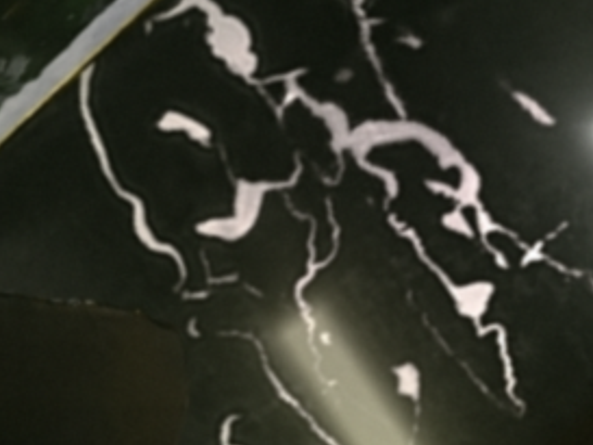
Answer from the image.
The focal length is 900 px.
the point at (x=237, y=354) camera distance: 19.0 cm
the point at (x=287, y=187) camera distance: 18.5 cm
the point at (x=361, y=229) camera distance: 18.2 cm
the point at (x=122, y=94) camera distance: 19.0 cm
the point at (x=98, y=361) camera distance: 8.7 cm
